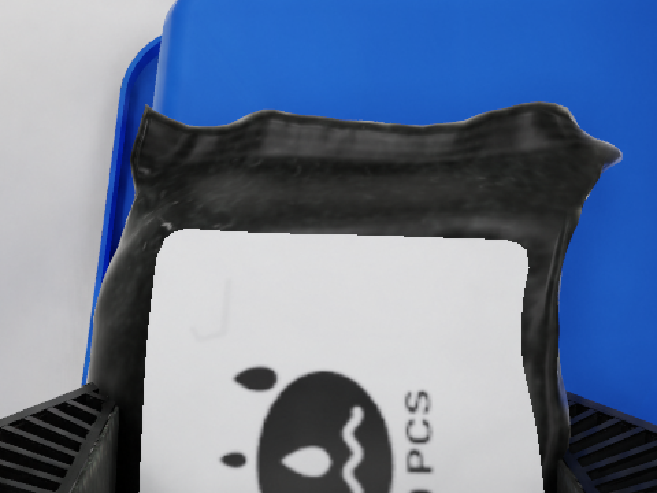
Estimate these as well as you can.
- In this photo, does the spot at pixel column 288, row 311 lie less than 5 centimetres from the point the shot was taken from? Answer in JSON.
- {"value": false}
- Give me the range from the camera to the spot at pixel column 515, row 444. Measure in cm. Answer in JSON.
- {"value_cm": 11.1}
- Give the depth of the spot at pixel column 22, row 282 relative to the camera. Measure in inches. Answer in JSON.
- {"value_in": 10.8}
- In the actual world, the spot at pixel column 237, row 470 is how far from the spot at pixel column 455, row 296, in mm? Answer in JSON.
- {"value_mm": 37}
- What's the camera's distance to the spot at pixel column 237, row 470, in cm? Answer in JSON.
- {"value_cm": 11.6}
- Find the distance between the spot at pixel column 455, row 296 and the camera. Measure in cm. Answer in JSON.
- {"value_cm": 11.9}
